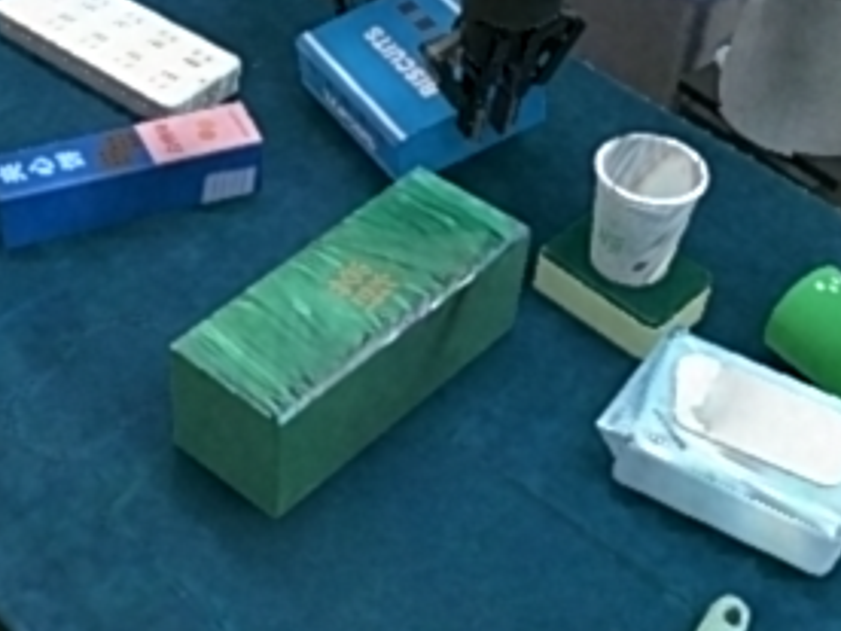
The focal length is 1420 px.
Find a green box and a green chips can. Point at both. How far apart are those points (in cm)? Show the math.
Green box: at (290, 339), depth ≈ 88.1 cm
Green chips can: at (815, 327), depth ≈ 94.6 cm
Difference in the image plane ≈ 35.2 cm
Depth difference = 94.6 - 88.1 = 6.5 cm
Distance = sqrt(difference in the image plane^2 + depth difference^2) = sqrt(35.2^2 + 6.5^2) = 35.8 cm
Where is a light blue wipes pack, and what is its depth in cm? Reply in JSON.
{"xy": [821, 483], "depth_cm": 85.6}
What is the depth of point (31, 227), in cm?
107.2
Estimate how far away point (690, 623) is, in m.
0.845
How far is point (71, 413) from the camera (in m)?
0.961
